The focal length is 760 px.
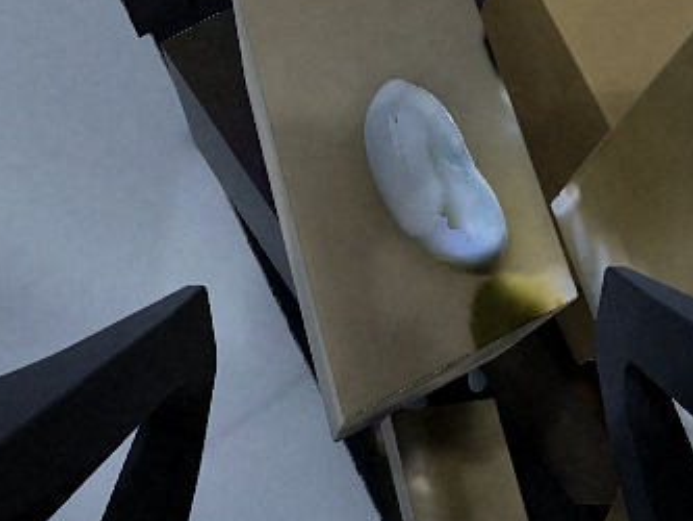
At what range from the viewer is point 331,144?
0.223 meters

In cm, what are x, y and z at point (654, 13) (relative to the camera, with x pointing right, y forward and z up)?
(9.8, 23.4, 7.9)

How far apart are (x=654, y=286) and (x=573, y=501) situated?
339 mm

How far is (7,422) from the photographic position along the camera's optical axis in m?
0.062

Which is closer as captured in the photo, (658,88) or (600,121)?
(658,88)

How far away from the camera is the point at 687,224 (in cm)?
14.8

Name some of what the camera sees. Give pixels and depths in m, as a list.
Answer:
- small carton (463, 449): 0.351 m

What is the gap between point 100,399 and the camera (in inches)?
2.96

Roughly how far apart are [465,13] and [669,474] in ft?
0.596

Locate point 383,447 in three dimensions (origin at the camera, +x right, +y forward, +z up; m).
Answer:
(0.020, 0.404, -0.098)

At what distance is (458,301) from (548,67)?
0.090m

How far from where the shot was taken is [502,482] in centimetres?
34.7

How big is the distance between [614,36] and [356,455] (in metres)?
0.255

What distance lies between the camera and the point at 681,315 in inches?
3.08

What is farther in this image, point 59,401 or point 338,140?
point 338,140

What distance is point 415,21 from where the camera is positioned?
0.778ft

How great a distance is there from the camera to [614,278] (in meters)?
0.100

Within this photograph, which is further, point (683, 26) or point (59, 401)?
point (683, 26)
